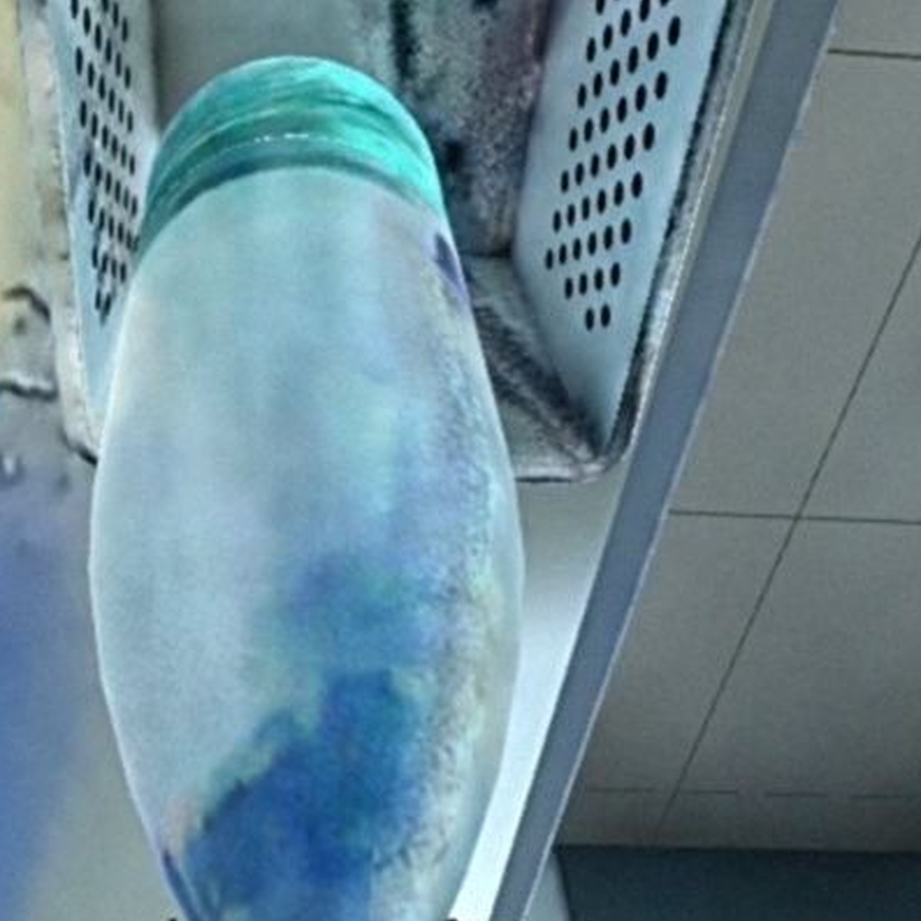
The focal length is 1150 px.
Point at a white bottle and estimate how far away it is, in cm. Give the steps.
Position in the image: (256, 428)
Endpoints: (90, 523), (517, 506)
Apparent span = √((517 − 90)² + (523 − 506)²) = 427 px
True span ≈ 6.9 cm
Distance = focal length × true span ÷ apparent span = 1150 × 6.9 ÷ 427 = 18.6 cm
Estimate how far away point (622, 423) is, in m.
0.337
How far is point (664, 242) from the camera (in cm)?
30.0
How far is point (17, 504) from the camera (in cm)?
49.2
